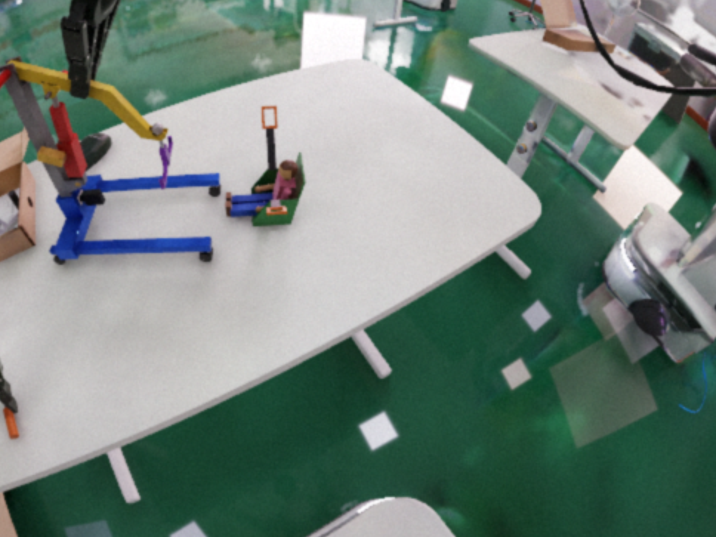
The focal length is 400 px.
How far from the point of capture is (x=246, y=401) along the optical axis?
111.9 centimetres

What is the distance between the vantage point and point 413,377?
1244 millimetres

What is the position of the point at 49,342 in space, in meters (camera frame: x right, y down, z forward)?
(-0.398, 0.102, 0.399)

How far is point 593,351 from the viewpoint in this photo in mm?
1389

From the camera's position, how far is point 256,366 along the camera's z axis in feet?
1.437

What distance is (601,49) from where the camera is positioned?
0.836 feet

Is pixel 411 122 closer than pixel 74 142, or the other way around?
pixel 74 142

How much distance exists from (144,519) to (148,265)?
872 mm

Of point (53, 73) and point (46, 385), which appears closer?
point (53, 73)

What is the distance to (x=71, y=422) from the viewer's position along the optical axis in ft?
1.156

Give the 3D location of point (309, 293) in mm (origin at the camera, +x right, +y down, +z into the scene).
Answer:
(-61, 32, 503)

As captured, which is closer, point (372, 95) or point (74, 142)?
point (74, 142)

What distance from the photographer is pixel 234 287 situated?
0.492 m

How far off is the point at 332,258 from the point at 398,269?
9.3 cm

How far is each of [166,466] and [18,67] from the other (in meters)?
1.077

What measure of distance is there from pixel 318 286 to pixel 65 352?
1.139 feet

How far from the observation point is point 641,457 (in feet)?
3.769

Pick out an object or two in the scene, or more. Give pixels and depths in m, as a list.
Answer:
- doll [247, 206]: 0.550 m
- grey forked bar [39, 127]: 0.339 m
- boom [130, 120]: 0.370 m
- ram [73, 166]: 0.396 m
